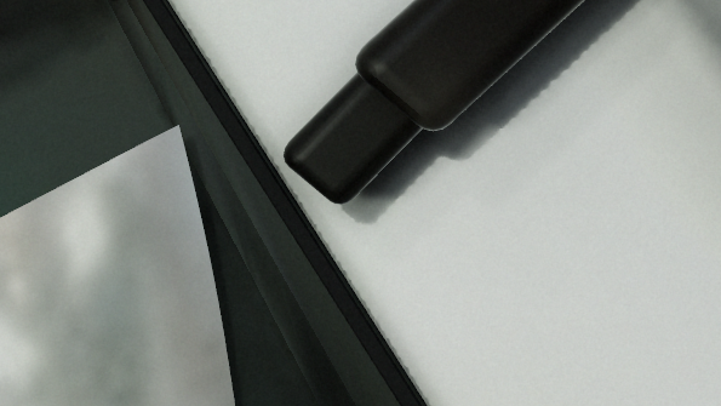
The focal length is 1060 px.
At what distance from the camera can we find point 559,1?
0.545 ft

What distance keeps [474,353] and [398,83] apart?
0.047m

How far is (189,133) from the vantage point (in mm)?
181

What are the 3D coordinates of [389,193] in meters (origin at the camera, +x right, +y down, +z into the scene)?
(0.005, -0.002, 0.181)

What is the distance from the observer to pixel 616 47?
0.598 feet

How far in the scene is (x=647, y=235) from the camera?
177mm

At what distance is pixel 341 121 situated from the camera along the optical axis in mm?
168

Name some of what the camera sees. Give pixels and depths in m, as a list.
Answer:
- small black stick (353, 144): 0.168 m

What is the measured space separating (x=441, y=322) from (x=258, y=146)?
43mm

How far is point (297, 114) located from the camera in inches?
7.26

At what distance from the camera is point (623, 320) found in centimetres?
17.5

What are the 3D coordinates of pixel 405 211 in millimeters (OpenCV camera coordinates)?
(8, 1, 180)

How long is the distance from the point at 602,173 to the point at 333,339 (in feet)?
0.175

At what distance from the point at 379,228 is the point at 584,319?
0.037 m

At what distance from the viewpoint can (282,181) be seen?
0.589ft
